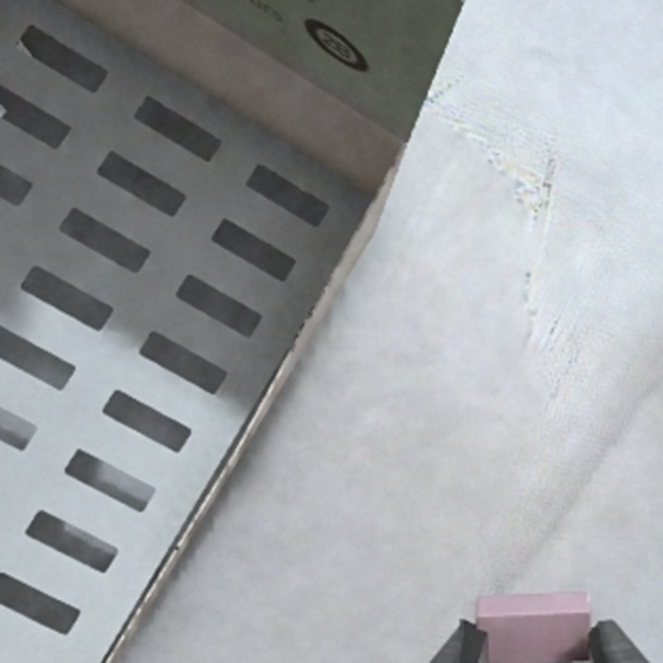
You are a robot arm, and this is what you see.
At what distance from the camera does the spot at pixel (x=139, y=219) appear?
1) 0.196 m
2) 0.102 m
1) 0.196 m
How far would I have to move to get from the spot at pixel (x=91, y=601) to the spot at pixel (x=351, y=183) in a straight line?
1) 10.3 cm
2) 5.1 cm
1) 10.3 cm
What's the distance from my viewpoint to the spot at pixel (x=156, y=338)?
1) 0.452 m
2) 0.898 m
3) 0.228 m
3) 0.228 m
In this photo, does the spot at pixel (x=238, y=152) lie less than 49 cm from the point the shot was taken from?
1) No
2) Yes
2) Yes
